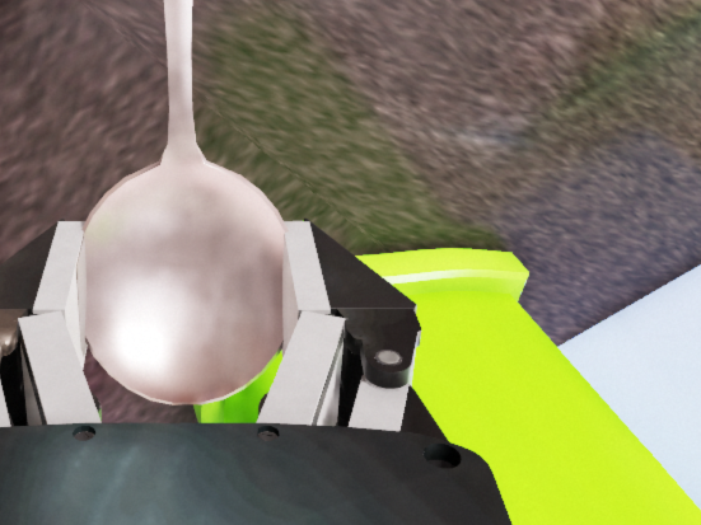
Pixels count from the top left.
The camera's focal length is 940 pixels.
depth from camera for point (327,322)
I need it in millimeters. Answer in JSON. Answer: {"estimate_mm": 175}
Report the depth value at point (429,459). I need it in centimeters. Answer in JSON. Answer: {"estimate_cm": 12.9}
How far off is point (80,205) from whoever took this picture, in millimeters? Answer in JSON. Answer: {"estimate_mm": 305}
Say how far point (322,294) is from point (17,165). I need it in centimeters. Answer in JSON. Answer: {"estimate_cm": 14.9}
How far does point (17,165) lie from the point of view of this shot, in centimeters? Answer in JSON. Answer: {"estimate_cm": 28.7}
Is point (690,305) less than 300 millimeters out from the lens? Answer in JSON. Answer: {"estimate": false}
